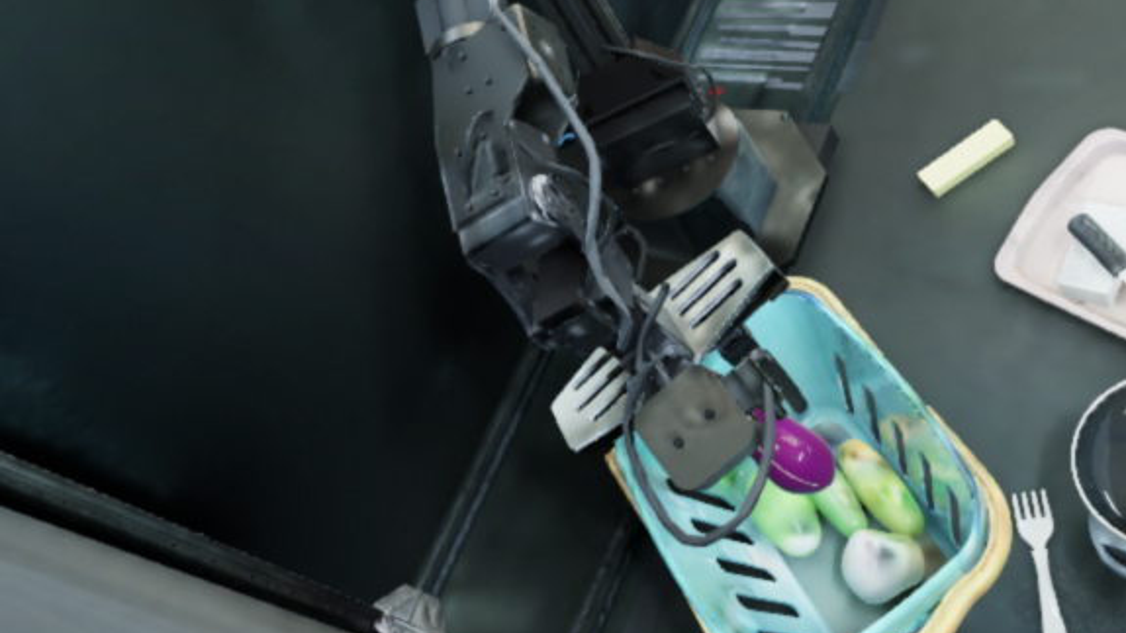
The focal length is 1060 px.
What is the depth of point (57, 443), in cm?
65.4
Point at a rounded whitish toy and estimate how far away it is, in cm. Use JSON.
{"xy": [874, 563], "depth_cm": 69.5}
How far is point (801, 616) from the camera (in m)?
0.738
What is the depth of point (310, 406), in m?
0.799
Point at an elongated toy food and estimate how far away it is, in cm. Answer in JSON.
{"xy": [897, 516], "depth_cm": 72.2}
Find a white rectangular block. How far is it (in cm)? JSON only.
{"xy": [1079, 275], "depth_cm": 74.8}
